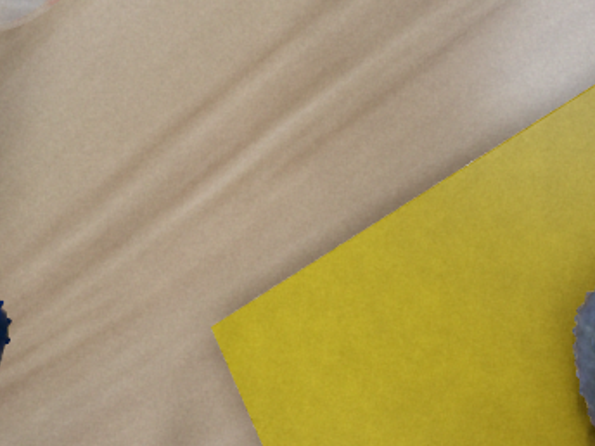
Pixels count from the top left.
**Let me know the depth of pixel column 308, row 78. (in inches)**
5.1

**Does pixel column 329, row 30 lie beyond 9 inches of the camera? True or false?**
false

**Which is further into the scene, pixel column 499, row 360 or pixel column 343, row 12?**
pixel column 343, row 12

**What depth does the camera see pixel column 243, row 232 at, in inches?**
5.4

